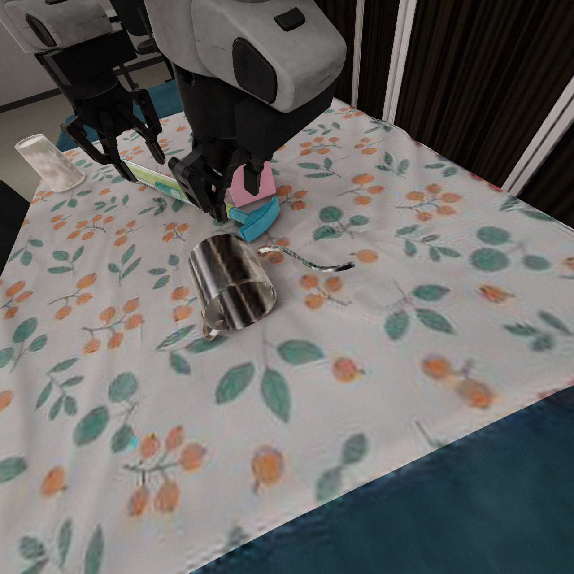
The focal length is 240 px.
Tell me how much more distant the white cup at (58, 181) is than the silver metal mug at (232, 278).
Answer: 29.4 centimetres.
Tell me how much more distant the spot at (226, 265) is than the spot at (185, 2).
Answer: 9.4 centimetres.
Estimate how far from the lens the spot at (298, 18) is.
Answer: 13.8 centimetres.
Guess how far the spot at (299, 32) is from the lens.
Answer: 13.8 centimetres.
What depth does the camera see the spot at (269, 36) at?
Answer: 13.0 centimetres.
